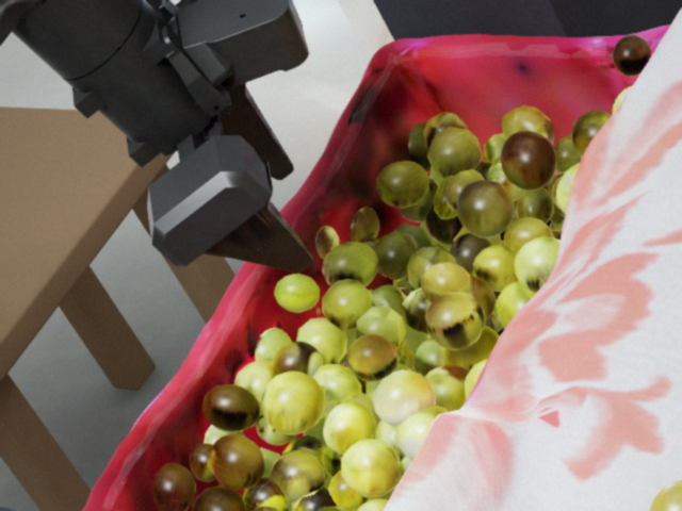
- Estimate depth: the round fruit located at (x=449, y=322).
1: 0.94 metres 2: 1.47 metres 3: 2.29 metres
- 2
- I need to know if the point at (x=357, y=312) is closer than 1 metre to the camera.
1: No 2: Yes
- 1
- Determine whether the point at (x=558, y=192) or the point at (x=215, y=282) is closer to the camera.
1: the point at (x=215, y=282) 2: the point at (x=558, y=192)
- 2
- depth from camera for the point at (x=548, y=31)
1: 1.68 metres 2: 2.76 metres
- 1
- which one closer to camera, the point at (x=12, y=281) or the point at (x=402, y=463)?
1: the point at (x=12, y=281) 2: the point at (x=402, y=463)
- 2
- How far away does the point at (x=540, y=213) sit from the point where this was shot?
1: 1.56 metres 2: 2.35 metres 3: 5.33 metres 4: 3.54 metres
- 1
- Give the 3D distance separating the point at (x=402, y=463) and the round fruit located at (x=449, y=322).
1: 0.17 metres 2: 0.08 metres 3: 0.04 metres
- 2
